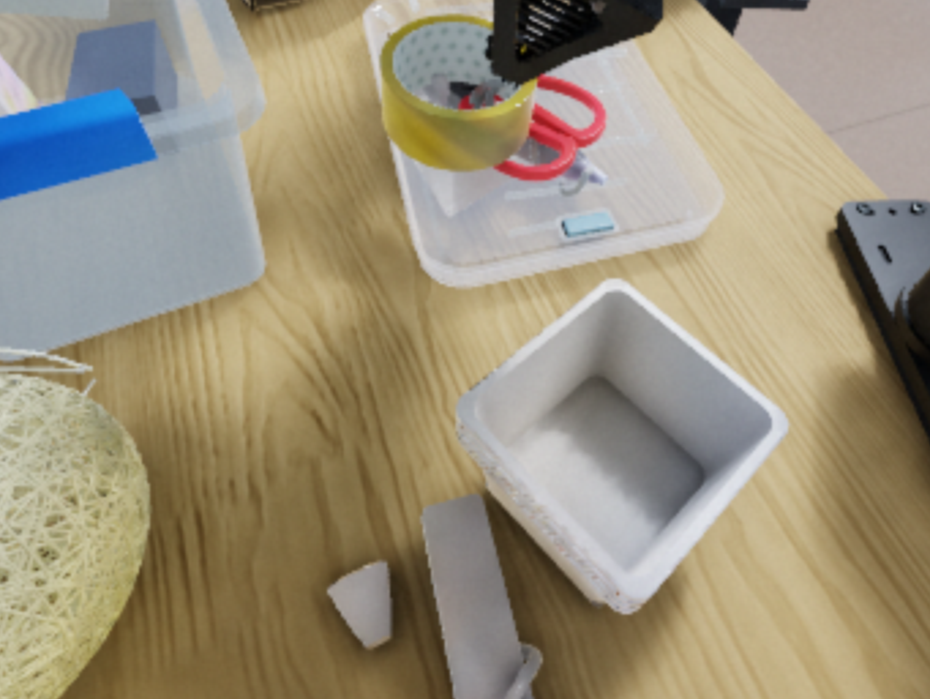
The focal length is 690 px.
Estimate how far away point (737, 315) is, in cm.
41.5
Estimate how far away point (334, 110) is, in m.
0.489
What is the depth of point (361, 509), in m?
0.325
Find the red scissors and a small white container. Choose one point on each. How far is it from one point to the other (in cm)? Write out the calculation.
Red scissors: pixel (557, 132), depth: about 43.8 cm
Small white container: pixel (634, 473), depth: about 32.1 cm
Gap in the image plane: about 18.2 cm
Depth gap = 43.8 - 32.1 = 11.7 cm
Distance = sqrt(gap in the image plane^2 + depth gap^2) = sqrt(18.2^2 + 11.7^2) = 21.6 cm
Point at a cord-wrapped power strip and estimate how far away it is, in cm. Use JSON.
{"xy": [492, 689], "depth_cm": 25.6}
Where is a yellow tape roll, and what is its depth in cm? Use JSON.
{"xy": [451, 34], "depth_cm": 41.8}
